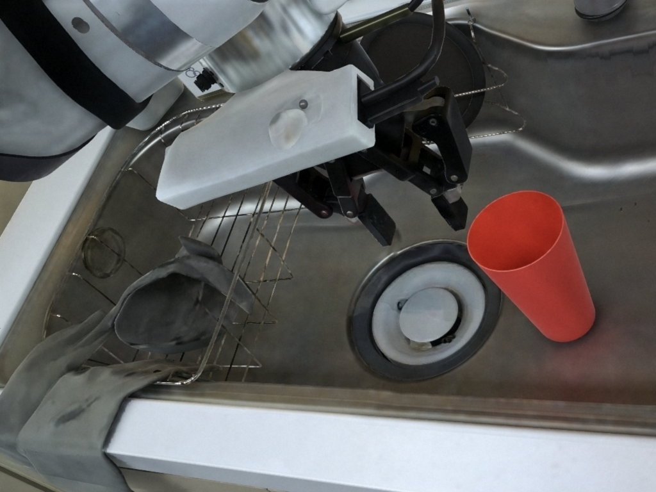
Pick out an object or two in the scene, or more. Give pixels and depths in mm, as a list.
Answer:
- grey cloth (70, 408): 722 mm
- small wire rack (504, 82): 802 mm
- large wire dish rack (180, 383): 701 mm
- red cup (538, 229): 714 mm

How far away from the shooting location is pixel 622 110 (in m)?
0.770

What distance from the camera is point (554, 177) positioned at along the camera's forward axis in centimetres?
86.9

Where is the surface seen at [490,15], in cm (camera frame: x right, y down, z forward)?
(17.7, -25.0, 81.0)

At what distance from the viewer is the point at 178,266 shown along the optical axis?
82.2 centimetres

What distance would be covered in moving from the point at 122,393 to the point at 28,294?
281 mm

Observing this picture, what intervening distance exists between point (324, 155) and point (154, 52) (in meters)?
0.099

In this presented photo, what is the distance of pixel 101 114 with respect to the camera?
31.7 centimetres

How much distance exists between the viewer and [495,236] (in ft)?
2.341

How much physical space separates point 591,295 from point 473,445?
31.2cm

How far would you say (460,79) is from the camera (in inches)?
33.15

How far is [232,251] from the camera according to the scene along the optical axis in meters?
1.068

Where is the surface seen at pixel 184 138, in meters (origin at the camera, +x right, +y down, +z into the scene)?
(-0.079, -0.060, 0.412)

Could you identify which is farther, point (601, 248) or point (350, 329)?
point (350, 329)

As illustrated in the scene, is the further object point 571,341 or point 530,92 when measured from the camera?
point 530,92

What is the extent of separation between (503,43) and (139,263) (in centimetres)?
55.0

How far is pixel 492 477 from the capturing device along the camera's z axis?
0.497 m

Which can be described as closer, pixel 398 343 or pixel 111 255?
pixel 398 343
